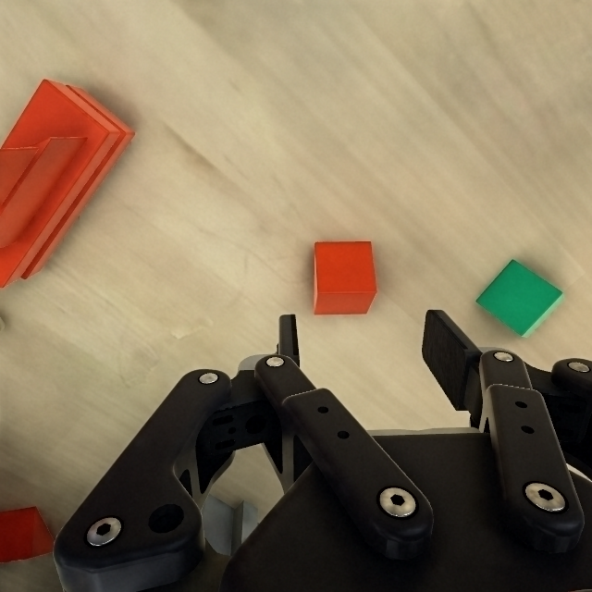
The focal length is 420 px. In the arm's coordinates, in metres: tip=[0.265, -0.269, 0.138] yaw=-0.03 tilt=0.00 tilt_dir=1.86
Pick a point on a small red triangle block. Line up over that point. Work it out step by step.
Small red triangle block: at (345, 274)
Going straight down, the gripper lands at: (344, 295)
Error right in the picture ~ 0.001 m
Error up in the picture ~ 0.009 m
Picture right, in the arm's axes = (cos(yaw), sin(yaw)) = (cos(-0.03), sin(-0.03)) = (1.000, -0.030)
Picture up, in the arm's axes = (-sin(yaw), cos(yaw)) = (0.030, 1.000)
Move = error right * picture right + error up * picture up = 0.001 * (1.000, -0.030) + 0.009 * (0.030, 1.000) = (0.001, 0.009) m
Target = tip + move = (0.265, -0.269) + (0.001, 0.009) = (0.266, -0.260) m
Length of the move = sqrt(0.001**2 + 0.009**2) = 0.009 m
Lined up before moving (within 0.02 m)? 0.009 < 0.02, so yes
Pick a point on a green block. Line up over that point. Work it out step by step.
Green block: at (509, 295)
Going straight down, the gripper lands at: (344, 295)
Error right in the picture ~ 0.089 m
Error up in the picture ~ -0.006 m
Picture right, in the arm's axes = (cos(yaw), sin(yaw)) = (cos(-0.03), sin(-0.03)) = (1.000, -0.030)
Picture up, in the arm's axes = (-sin(yaw), cos(yaw)) = (0.030, 1.000)
Move = error right * picture right + error up * picture up = 0.089 * (1.000, -0.030) + (-0.006) * (0.030, 1.000) = (0.089, -0.009) m
Target = tip + move = (0.265, -0.269) + (0.089, -0.009) = (0.354, -0.278) m
Length of the move = sqrt(0.089**2 + (-0.009)**2) = 0.089 m
Lined up before moving (within 0.02 m)? 0.089 >= 0.02, so no
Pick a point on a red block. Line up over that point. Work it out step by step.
Red block: at (54, 97)
Going straight down, the gripper lands at: (344, 295)
Error right in the picture ~ -0.118 m
Error up in the picture ~ 0.088 m
Picture right, in the arm's axes = (cos(yaw), sin(yaw)) = (cos(-0.03), sin(-0.03)) = (1.000, -0.030)
Picture up, in the arm's axes = (-sin(yaw), cos(yaw)) = (0.030, 1.000)
Move = error right * picture right + error up * picture up = -0.118 * (1.000, -0.030) + 0.088 * (0.030, 1.000) = (-0.115, 0.092) m
Target = tip + move = (0.265, -0.269) + (-0.115, 0.092) = (0.150, -0.177) m
Length of the move = sqrt((-0.115)**2 + 0.092**2) = 0.147 m
Lined up before moving (within 0.02 m)? 0.147 >= 0.02, so no
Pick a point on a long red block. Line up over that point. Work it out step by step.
Long red block: at (66, 226)
Going straight down, the gripper lands at: (344, 295)
Error right in the picture ~ -0.133 m
Error up in the picture ~ 0.034 m
Picture right, in the arm's axes = (cos(yaw), sin(yaw)) = (cos(-0.03), sin(-0.03)) = (1.000, -0.030)
Picture up, in the arm's axes = (-sin(yaw), cos(yaw)) = (0.030, 1.000)
Move = error right * picture right + error up * picture up = -0.133 * (1.000, -0.030) + 0.034 * (0.030, 1.000) = (-0.132, 0.038) m
Target = tip + move = (0.265, -0.269) + (-0.132, 0.038) = (0.133, -0.231) m
Length of the move = sqrt((-0.132)**2 + 0.038**2) = 0.137 m
Lined up before moving (within 0.02 m)? 0.137 >= 0.02, so no
